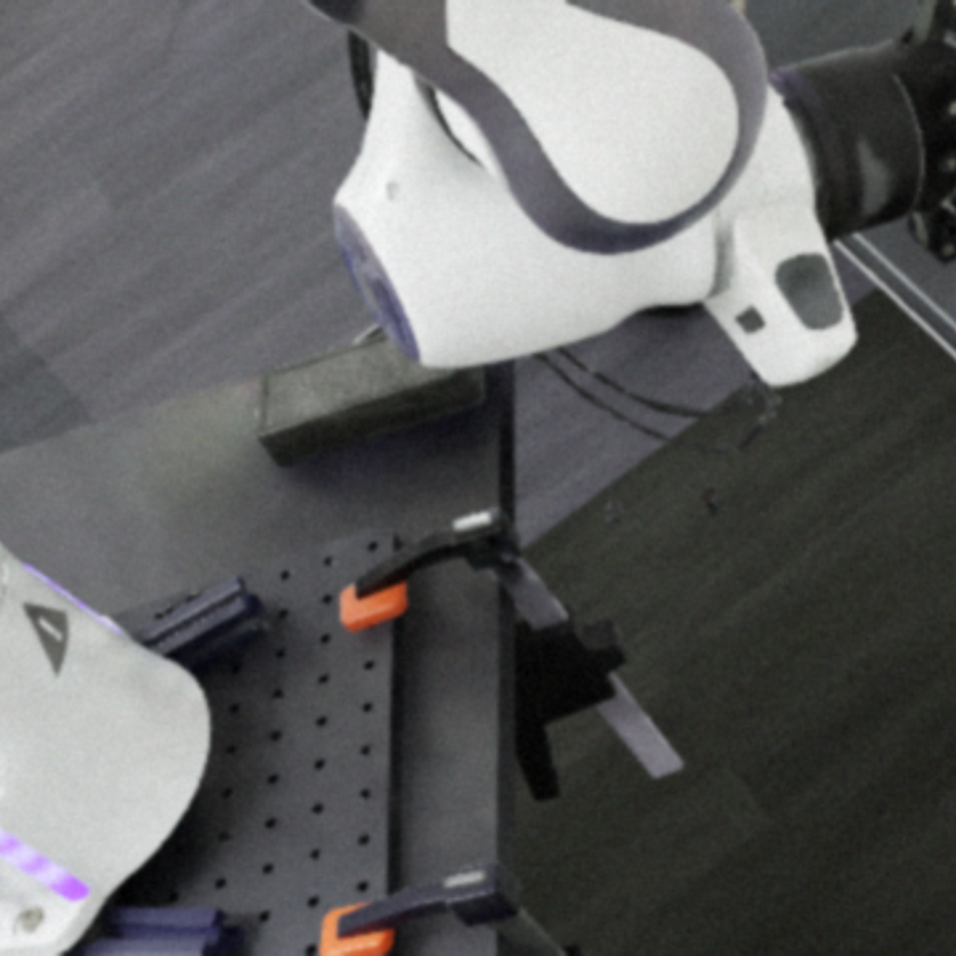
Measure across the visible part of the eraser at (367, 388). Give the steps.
Real size: about 5.6 cm
Edges: (352, 342), (383, 435)
Size in the image = sqrt((383 - 352)^2 + (435 - 342)^2) = 98 px
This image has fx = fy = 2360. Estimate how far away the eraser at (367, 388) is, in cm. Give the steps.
Distance from the camera = focal length * real size / size in the image = 2360 * 5.6 / 98 = 134.9 cm
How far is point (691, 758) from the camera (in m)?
2.322
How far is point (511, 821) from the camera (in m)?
1.108
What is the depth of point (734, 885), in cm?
221.3
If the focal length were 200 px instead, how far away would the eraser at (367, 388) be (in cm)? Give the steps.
Distance from the camera = focal length * real size / size in the image = 200 * 5.6 / 98 = 11.4 cm
